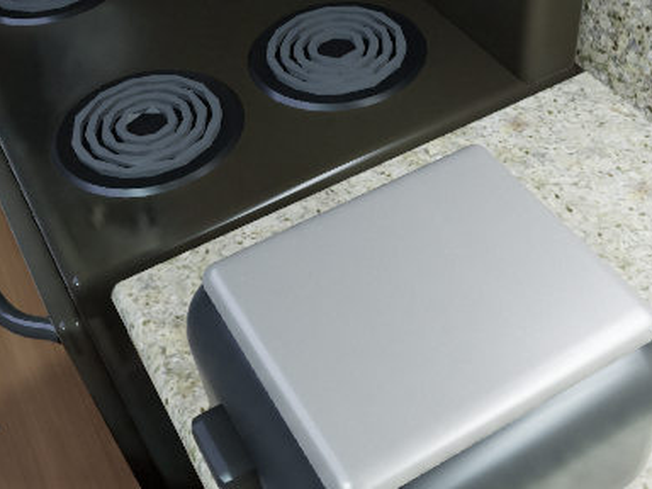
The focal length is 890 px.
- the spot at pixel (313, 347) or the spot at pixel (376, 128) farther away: The spot at pixel (376, 128).
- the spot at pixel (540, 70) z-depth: 102 centimeters.
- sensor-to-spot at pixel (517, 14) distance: 98 centimeters.
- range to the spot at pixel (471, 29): 108 centimeters.
